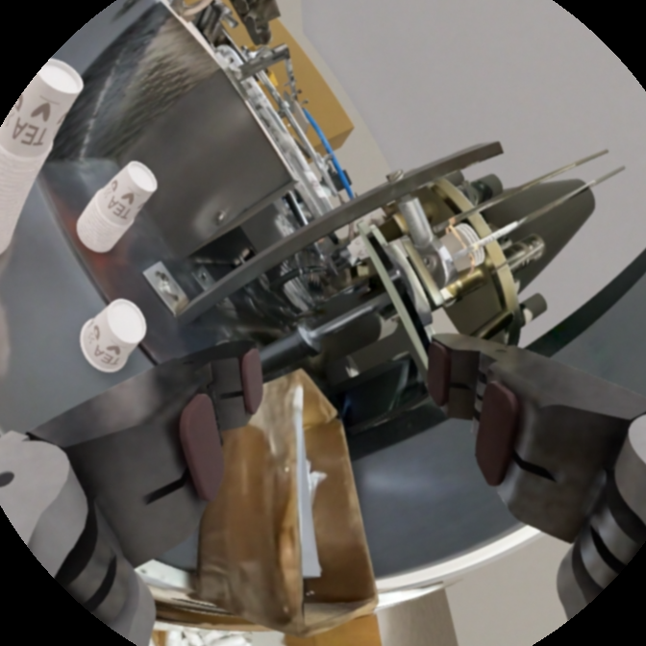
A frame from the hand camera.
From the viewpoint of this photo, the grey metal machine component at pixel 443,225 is 23.4 cm away.
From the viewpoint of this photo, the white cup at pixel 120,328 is 15.0 cm away.
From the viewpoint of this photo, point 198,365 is 8.9 cm away.
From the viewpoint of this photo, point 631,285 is 22.4 cm away.
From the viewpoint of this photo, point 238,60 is 26.1 cm away.
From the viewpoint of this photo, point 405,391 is 49.0 cm away.
